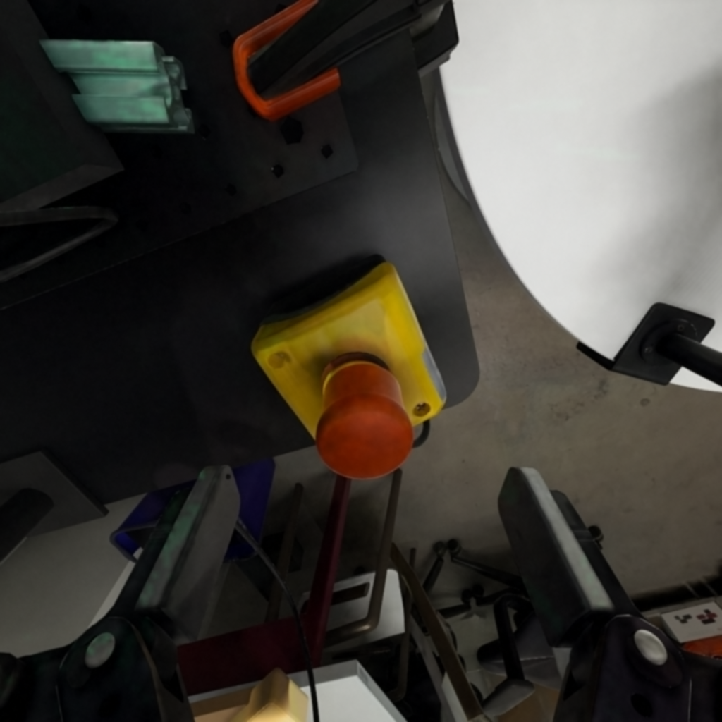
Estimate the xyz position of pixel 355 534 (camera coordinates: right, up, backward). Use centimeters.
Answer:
(-2.5, -81.1, -154.7)

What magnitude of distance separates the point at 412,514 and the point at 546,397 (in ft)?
2.511

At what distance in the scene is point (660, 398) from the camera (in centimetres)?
124.2

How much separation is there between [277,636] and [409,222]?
1027 millimetres

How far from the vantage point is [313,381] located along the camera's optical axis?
158mm

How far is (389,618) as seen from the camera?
118.7 cm

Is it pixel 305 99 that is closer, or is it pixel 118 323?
pixel 305 99

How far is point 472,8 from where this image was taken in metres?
0.253

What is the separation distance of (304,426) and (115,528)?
1.416 meters

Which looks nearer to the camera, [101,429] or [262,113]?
[262,113]

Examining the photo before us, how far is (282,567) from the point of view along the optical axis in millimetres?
1091

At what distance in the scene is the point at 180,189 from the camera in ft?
0.536

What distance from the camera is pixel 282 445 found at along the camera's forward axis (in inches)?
9.87

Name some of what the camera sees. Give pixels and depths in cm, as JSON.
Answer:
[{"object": "black stand", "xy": [655, 338], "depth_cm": 36.1}, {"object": "emergency stop button", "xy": [374, 433], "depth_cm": 11.7}]

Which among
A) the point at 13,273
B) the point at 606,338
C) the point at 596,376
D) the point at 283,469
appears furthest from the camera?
the point at 283,469

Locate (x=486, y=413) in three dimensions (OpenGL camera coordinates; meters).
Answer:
(0.479, -0.200, -1.262)

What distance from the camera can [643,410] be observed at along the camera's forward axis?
4.147 feet

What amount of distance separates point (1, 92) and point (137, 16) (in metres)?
0.062
